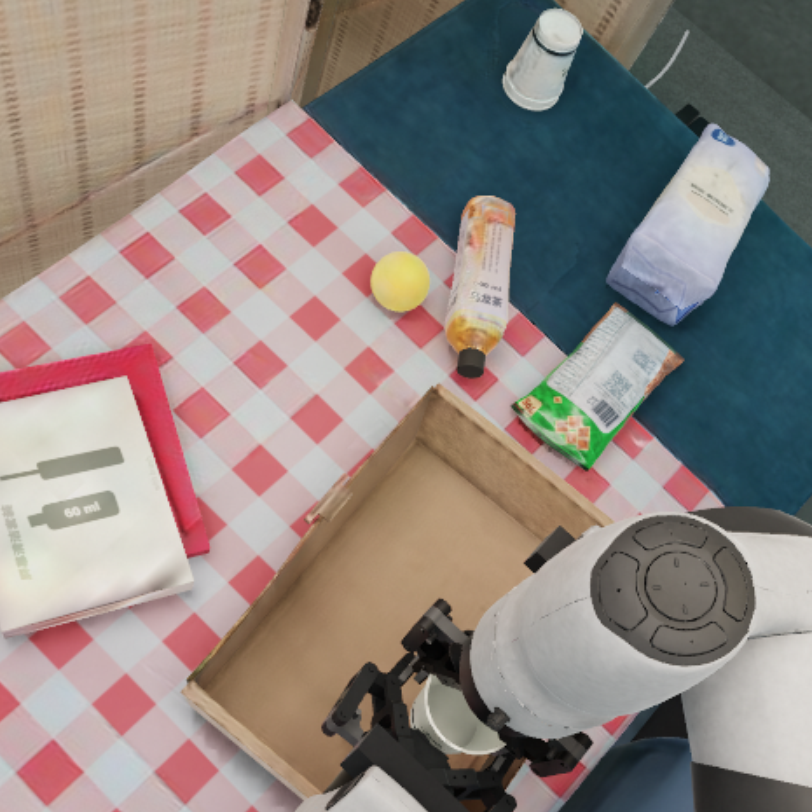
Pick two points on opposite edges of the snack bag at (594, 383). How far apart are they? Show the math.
Physical size ~ 9.2 cm
Edge pixels: (566, 358), (631, 415)
Size in pixels = sqrt((631 - 566)**2 + (415 - 358)**2) = 86 px
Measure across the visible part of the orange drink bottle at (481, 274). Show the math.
Physical size ~ 5.9 cm
Edge pixels: (454, 273), (509, 277)
Size in pixels = sqrt((509 - 454)**2 + (277 - 273)**2) = 55 px
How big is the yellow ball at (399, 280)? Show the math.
Physical size ~ 6.0 cm
Edge pixels: (399, 251), (399, 310)
Size in pixels = 310 - 251 = 59 px
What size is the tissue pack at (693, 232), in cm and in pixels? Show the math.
Physical size ~ 21.5 cm
Edge pixels: (642, 307), (751, 150)
Size in pixels = sqrt((751 - 642)**2 + (307 - 150)**2) = 191 px
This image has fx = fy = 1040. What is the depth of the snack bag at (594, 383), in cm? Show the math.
Depth = focal length * physical size / size in pixels = 1040 * 9.2 / 86 = 111.3 cm
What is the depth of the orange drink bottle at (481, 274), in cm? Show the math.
Depth = focal length * physical size / size in pixels = 1040 * 5.9 / 55 = 111.6 cm
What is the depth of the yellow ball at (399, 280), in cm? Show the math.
Depth = focal length * physical size / size in pixels = 1040 * 6.0 / 59 = 105.8 cm
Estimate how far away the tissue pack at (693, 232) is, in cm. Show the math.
Depth = focal length * physical size / size in pixels = 1040 * 21.5 / 191 = 117.1 cm
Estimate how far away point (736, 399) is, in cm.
116.7
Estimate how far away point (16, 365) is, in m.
1.01
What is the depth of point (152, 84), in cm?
113.6
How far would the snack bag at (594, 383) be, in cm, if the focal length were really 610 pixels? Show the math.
Depth = focal length * physical size / size in pixels = 610 * 9.2 / 86 = 65.3 cm
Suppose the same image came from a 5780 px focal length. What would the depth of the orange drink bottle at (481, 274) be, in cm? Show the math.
Depth = focal length * physical size / size in pixels = 5780 * 5.9 / 55 = 620.0 cm
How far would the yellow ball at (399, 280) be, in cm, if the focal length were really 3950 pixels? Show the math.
Depth = focal length * physical size / size in pixels = 3950 * 6.0 / 59 = 401.7 cm
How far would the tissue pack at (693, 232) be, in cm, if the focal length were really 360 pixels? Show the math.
Depth = focal length * physical size / size in pixels = 360 * 21.5 / 191 = 40.5 cm
